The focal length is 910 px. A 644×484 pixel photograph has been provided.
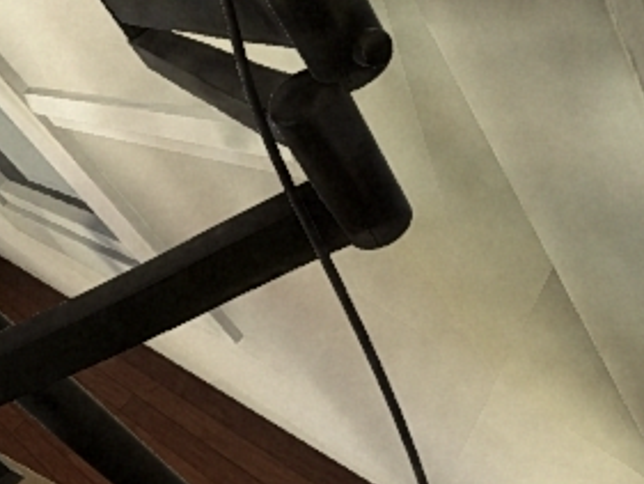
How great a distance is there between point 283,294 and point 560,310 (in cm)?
48.2

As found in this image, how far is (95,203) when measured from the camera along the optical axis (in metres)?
1.28

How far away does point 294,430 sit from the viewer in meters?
1.77

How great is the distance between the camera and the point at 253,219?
1.170 ft

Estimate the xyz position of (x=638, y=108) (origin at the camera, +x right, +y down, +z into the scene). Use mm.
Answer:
(134, -55, 415)

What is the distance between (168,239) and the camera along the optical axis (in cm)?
124.6

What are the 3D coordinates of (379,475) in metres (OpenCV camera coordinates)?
(0.098, 0.400, 1.538)

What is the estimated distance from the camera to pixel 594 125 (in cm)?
44.2

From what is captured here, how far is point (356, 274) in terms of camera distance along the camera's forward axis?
0.85 meters

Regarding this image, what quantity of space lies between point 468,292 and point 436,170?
143 millimetres

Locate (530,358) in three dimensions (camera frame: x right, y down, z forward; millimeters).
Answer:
(162, 93, 728)

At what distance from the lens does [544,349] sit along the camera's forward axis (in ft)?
2.29

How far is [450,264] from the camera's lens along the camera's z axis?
27.35 inches

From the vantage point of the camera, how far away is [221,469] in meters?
1.86
